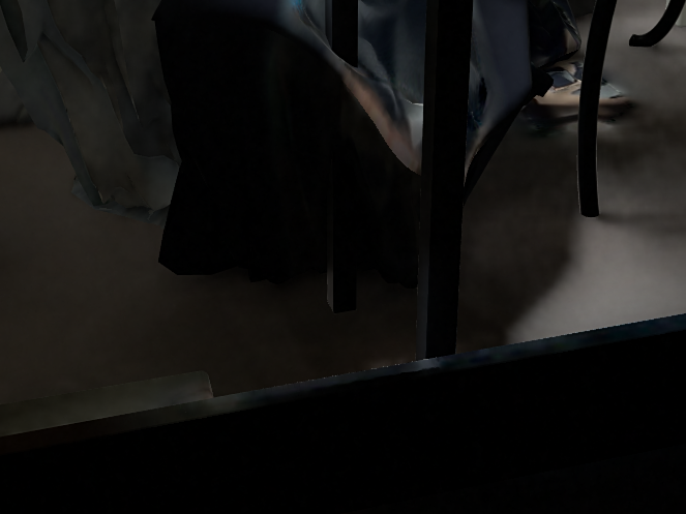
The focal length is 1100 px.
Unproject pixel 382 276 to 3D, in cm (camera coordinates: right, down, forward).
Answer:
(4.1, 2.0, 116.3)

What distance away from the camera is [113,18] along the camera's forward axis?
1.119 metres

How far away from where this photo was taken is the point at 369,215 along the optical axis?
109.1cm

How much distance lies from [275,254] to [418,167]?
0.764ft

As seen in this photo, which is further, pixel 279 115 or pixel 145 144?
pixel 145 144

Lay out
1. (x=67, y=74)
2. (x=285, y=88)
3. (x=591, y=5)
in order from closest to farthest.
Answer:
(x=285, y=88) < (x=67, y=74) < (x=591, y=5)

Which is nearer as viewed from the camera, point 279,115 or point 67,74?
point 279,115

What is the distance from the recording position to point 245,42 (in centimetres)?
96.5

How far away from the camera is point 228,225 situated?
1211 mm

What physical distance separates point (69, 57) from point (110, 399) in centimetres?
40.4

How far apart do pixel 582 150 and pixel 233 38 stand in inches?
19.47

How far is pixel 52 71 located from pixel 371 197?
0.388 m

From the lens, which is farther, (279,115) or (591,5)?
(591,5)

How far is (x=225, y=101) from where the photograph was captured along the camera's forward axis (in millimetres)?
998

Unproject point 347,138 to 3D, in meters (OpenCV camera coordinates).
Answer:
(0.004, -0.113, 1.043)

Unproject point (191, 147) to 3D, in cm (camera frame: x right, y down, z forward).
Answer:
(-13.8, -10.0, 100.3)

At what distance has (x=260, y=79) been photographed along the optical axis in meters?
0.993

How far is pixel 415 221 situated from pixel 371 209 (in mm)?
64

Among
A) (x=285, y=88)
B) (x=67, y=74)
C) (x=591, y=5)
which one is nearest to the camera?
(x=285, y=88)

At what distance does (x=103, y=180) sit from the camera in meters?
1.290

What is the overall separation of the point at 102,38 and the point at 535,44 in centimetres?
80.3

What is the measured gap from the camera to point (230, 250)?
122.1 cm

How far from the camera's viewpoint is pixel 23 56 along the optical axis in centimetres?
113.0
